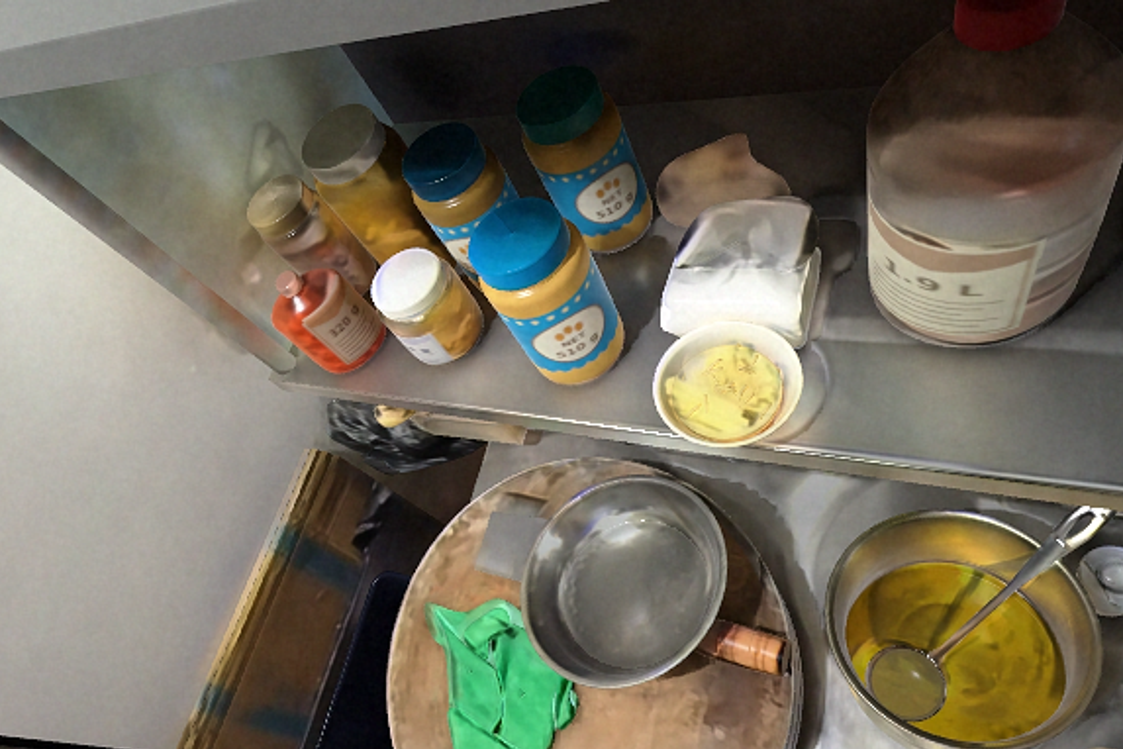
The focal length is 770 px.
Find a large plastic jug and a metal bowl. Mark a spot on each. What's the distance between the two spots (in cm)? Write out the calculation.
Large plastic jug: pixel (978, 212), depth ≈ 45.1 cm
Metal bowl: pixel (637, 593), depth ≈ 75.2 cm
Offset in the image plane ≈ 33.7 cm
Depth offset = 75.2 − 45.1 = 30.1 cm
Distance = √(offset in the image plane² + depth offset²) = √(33.7² + 30.1²) = 45.2 cm
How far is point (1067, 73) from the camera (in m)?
0.410
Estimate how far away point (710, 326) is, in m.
0.622
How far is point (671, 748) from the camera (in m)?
0.706
